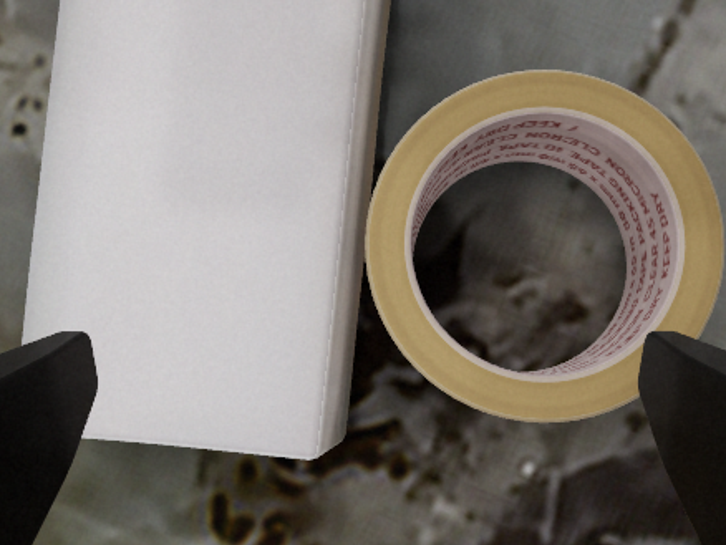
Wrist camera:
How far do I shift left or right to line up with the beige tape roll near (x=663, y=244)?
right: 8.4 cm
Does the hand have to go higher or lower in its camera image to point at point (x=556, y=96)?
up
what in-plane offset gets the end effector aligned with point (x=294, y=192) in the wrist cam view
left: 2.1 cm / up: 0.2 cm
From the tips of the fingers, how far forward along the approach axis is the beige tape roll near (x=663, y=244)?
around 9.7 cm
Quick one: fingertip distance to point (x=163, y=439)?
around 11.0 cm
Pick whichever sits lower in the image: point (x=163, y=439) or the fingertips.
point (x=163, y=439)
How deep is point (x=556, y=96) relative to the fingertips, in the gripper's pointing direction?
around 10.7 cm
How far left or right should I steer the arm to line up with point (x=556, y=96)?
right: 5.1 cm
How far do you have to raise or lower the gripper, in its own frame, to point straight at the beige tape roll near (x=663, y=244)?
down: 1.3 cm
